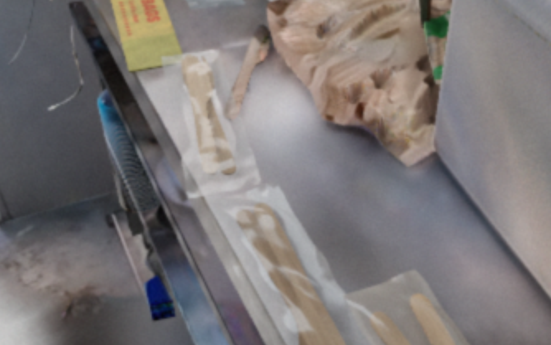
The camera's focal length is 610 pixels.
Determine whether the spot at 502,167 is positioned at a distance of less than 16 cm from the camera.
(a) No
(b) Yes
a
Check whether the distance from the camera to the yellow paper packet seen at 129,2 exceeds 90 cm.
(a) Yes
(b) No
b
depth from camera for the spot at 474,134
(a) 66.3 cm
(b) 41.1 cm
b
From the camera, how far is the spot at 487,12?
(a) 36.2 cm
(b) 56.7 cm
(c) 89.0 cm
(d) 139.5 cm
a
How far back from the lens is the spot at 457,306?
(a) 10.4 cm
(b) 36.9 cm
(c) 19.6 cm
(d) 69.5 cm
b
